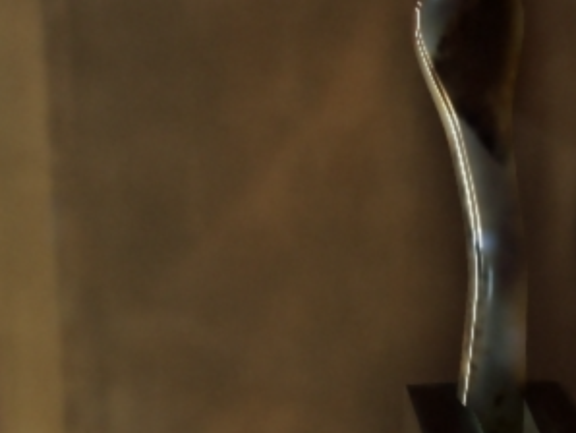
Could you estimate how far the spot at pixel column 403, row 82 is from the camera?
6.5 inches

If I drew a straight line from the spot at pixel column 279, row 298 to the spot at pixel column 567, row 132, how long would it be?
1.9 inches

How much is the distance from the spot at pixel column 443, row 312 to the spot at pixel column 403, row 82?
1.4 inches

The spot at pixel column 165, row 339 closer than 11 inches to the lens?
Yes

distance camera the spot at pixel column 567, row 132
6.8 inches

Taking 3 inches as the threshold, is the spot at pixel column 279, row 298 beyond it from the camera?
Yes

